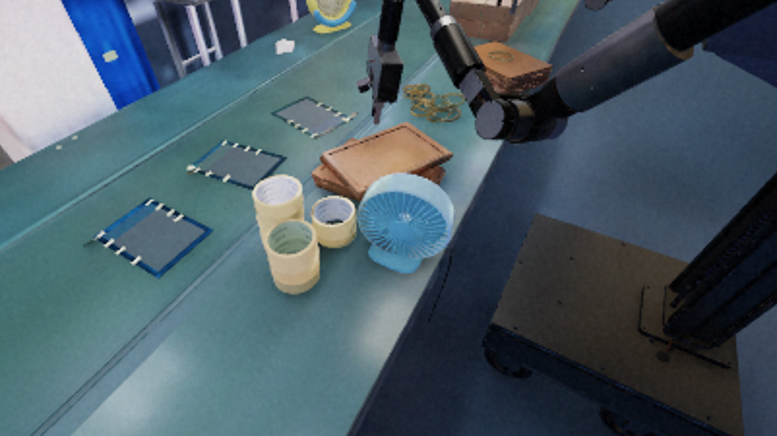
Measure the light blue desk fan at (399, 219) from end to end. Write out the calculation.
Physical span ≈ 16.5 cm
Edge pixels: (360, 203), (449, 241)
Span in the image = √((449 - 360)² + (241 - 203)²) = 97 px
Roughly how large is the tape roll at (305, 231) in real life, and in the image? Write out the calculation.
Physical span ≈ 9.5 cm
Edge pixels: (285, 220), (298, 273)
Span in the image = √((298 - 285)² + (273 - 220)²) = 55 px
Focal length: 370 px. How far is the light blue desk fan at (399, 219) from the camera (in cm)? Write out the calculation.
Depth = focal length · physical span / span in the image = 370 · 16.5 / 97 = 62.9 cm
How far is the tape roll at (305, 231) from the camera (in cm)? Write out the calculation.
Depth = focal length · physical span / span in the image = 370 · 9.5 / 55 = 63.9 cm
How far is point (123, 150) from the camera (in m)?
1.03
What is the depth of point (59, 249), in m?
0.78
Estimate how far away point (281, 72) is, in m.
1.35
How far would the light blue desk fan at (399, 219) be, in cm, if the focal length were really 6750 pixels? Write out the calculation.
Depth = focal length · physical span / span in the image = 6750 · 16.5 / 97 = 1148.2 cm
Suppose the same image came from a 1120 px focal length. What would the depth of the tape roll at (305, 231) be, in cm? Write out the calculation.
Depth = focal length · physical span / span in the image = 1120 · 9.5 / 55 = 193.5 cm
